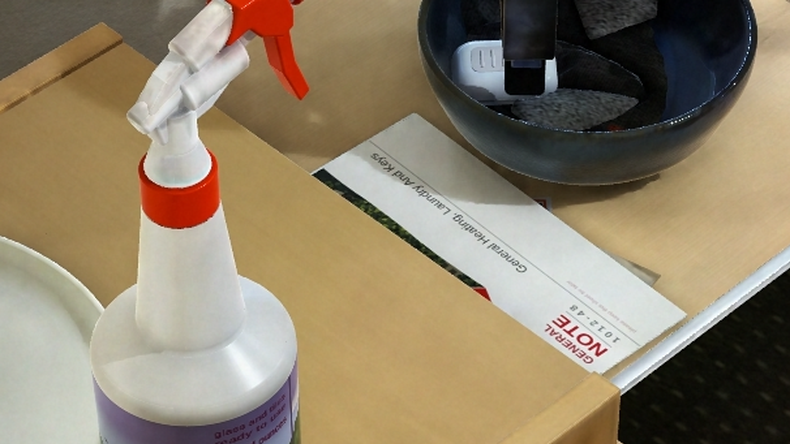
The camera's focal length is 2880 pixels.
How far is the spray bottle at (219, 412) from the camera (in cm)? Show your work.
True size ≈ 8.7 cm
Endpoints: (98, 419), (299, 409)
Size in the image = sqrt((299 - 98)^2 + (419 - 409)^2) = 201 px
Distance = focal length * true size / size in the image = 2880 * 8.7 / 201 = 124.7 cm
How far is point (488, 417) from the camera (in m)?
1.399
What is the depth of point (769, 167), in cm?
158.3
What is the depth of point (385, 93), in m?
1.622
